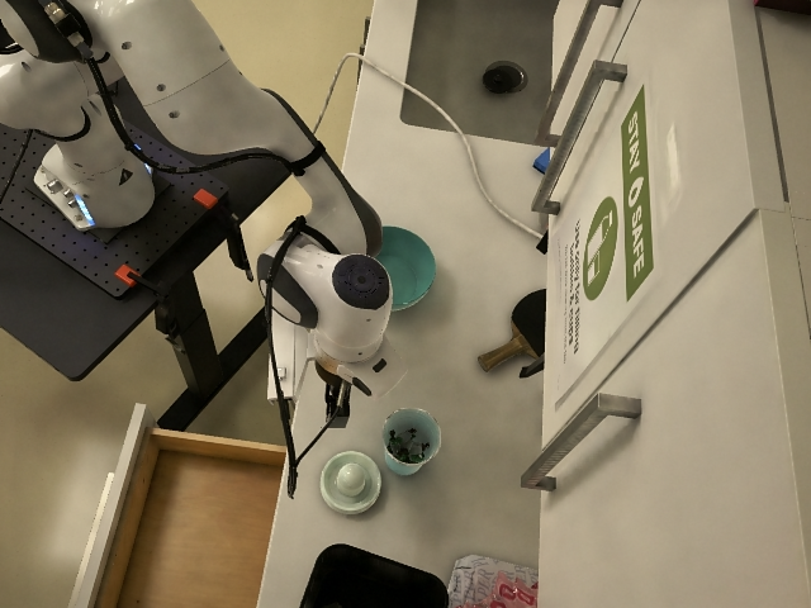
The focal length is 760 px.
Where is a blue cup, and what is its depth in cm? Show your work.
Pixel: (423, 423)
Edge pixels: (411, 407), (411, 473)
Size in pixels = 473 - 407 = 66 px
Actual size ≈ 11.1 cm
Depth = focal length · actual size / size in pixels = 760 · 11.1 / 66 = 127.8 cm
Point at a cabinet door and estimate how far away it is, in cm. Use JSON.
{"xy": [695, 155], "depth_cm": 52.1}
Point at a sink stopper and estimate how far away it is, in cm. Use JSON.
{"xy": [497, 81], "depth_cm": 190.1}
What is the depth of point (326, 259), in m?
0.89
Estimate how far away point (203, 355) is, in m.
1.92
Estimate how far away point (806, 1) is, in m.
0.50
